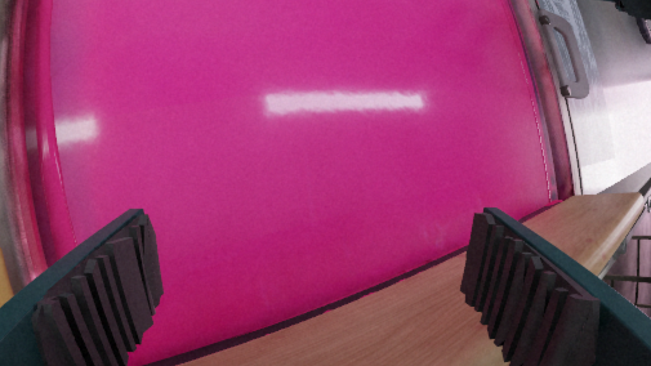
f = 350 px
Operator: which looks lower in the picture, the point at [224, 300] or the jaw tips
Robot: The point at [224, 300] is lower in the picture.
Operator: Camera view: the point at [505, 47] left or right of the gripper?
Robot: To bring the tool in line with the point at [505, 47], nudge it right.
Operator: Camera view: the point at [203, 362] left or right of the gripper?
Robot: To bring the tool in line with the point at [203, 362], nudge it left.
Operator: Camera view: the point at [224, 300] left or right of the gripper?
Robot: To bring the tool in line with the point at [224, 300], nudge it left.
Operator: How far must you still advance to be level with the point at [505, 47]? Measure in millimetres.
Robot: Ignoring sideways offset, the point at [505, 47] is ahead of the fingertips along the gripper's axis by 283 mm.
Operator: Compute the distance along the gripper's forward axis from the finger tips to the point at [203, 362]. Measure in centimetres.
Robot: In the pointing direction, the distance still to close between the jaws and the point at [203, 362] is 3.0 cm.
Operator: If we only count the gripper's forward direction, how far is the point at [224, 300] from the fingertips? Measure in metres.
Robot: The along-axis distance from the fingertips to the point at [224, 300] works out to 0.075 m.
